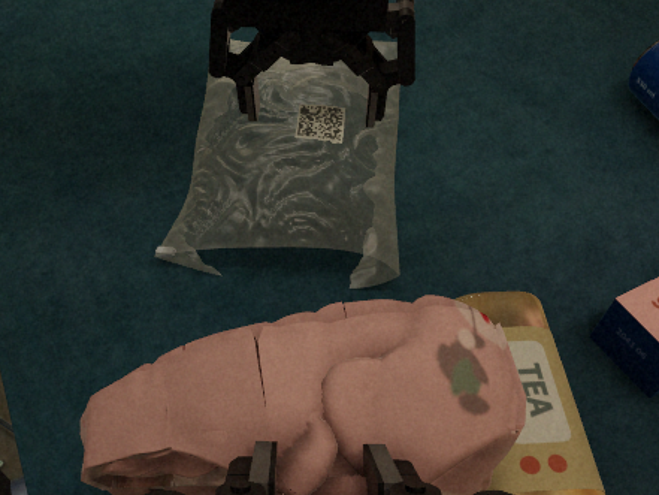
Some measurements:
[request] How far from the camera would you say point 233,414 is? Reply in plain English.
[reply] The range from the camera to point 233,414 is 20.7 cm.
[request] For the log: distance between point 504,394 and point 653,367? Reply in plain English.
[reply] A straight line from point 504,394 to point 653,367 would be 27.9 cm long.
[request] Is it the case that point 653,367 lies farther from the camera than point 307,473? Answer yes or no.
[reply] yes
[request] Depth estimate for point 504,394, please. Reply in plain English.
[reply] Looking through the camera, point 504,394 is about 21.0 cm away.
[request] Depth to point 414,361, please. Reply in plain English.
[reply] The z-distance from the camera to point 414,361 is 21.0 cm.
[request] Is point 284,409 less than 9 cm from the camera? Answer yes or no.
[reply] no
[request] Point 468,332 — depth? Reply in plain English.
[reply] From the lens, point 468,332 is about 21.9 cm away.
